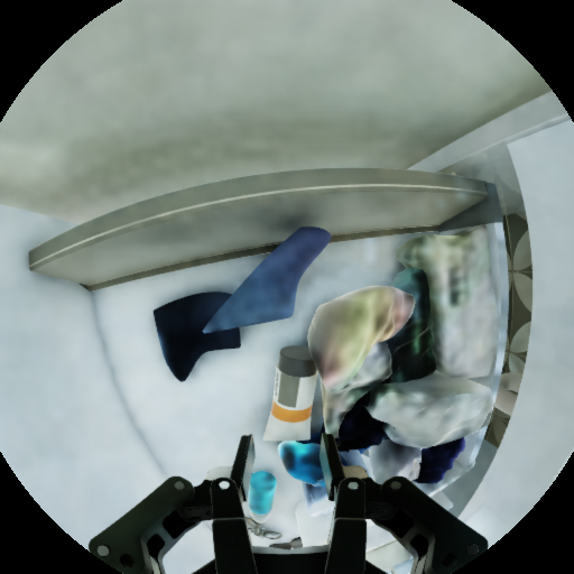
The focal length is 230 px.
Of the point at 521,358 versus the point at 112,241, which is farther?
the point at 521,358

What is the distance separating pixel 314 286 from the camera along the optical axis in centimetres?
16.9

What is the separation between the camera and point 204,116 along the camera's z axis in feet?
0.28

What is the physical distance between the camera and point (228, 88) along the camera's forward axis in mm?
69

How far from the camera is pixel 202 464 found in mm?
166

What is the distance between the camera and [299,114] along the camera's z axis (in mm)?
99

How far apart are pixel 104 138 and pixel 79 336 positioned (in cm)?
13.9

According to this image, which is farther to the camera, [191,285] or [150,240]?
[191,285]

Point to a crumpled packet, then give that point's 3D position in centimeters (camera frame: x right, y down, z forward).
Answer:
(418,403), at (9.0, 7.9, 12.3)

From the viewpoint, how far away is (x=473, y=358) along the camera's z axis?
0.444 ft

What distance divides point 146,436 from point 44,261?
0.584 ft

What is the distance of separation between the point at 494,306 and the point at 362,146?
0.16 meters

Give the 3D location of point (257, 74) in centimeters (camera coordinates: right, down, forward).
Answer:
(-1.2, -8.7, 6.4)

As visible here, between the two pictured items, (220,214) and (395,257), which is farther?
(395,257)

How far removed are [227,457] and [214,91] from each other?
0.27 metres

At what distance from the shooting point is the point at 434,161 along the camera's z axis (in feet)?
0.42

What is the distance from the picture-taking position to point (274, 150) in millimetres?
138

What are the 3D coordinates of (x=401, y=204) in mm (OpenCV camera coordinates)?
(71, -51, 123)
